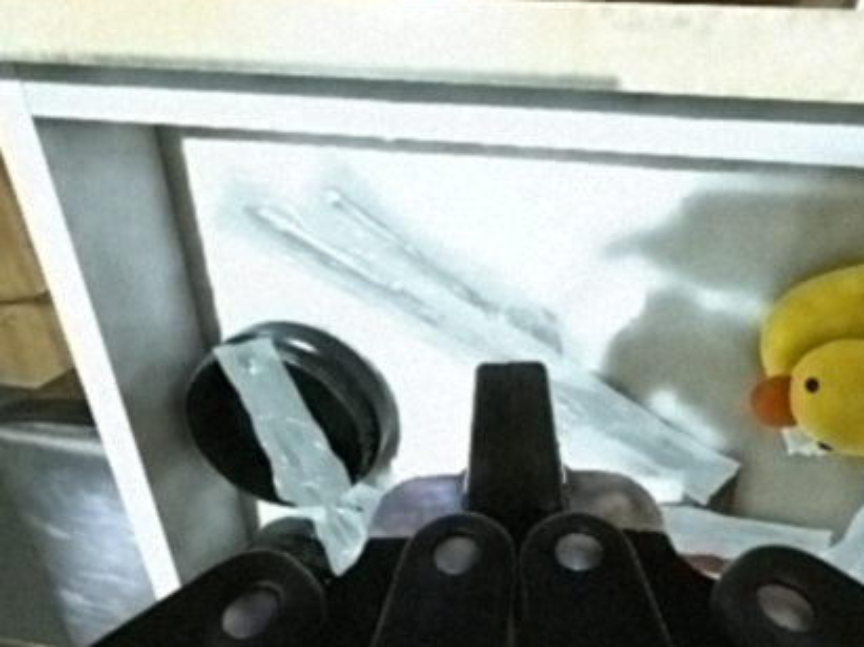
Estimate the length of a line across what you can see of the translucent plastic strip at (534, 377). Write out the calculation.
Physical span ≈ 26.5 cm
Edge pixels: (214, 193), (721, 485)
Span in the image = sqrt((721 - 214)^2 + (485 - 193)^2) = 585 px
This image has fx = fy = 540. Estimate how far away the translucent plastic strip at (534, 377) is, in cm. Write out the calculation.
Depth = focal length * physical span / span in the image = 540 * 26.5 / 585 = 24.5 cm
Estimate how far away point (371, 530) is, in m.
0.065
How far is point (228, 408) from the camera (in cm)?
28.5
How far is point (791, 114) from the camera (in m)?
0.147
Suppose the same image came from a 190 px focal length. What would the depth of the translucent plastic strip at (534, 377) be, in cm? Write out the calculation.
Depth = focal length * physical span / span in the image = 190 * 26.5 / 585 = 8.6 cm
